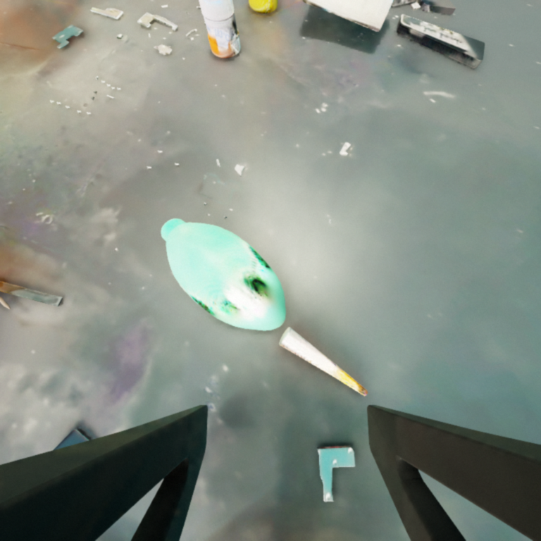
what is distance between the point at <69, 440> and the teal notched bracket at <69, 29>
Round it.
About 41cm.

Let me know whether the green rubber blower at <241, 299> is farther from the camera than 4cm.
Yes.

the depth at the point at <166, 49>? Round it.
About 21cm.

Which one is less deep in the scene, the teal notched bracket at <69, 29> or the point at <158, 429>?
The point at <158, 429>.

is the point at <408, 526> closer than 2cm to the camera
No.

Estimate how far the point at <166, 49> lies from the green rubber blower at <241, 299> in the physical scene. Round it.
About 30cm.

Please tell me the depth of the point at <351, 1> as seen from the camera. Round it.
About 19cm.

